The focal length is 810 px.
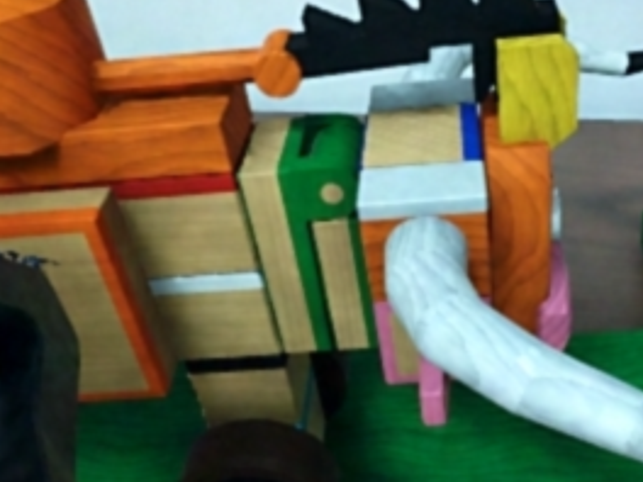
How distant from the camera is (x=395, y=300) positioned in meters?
0.18

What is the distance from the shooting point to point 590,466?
282 millimetres

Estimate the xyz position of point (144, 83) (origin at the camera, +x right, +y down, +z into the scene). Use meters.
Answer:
(-0.044, -0.039, 0.216)

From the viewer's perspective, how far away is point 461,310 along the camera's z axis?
15.8 centimetres

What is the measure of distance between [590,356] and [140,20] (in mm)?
432

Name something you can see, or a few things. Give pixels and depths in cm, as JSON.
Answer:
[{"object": "orange wooden toy", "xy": [71, 120], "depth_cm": 21.4}, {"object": "wooden block", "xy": [422, 130], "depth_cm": 21.9}, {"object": "horn", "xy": [434, 259], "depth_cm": 17.7}]

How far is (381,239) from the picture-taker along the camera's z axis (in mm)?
199

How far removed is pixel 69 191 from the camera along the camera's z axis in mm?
220

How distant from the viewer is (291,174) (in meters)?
0.21

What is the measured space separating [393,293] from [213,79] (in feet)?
0.25

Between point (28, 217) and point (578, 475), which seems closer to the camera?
point (28, 217)

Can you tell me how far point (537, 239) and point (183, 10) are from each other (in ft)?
1.49

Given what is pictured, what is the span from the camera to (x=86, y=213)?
209 millimetres

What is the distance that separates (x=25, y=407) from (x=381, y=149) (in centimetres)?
12.3

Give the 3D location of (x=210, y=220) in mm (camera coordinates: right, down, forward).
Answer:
(-29, -5, 223)

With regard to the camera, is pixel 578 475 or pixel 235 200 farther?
pixel 578 475

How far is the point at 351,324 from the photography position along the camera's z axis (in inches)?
9.43
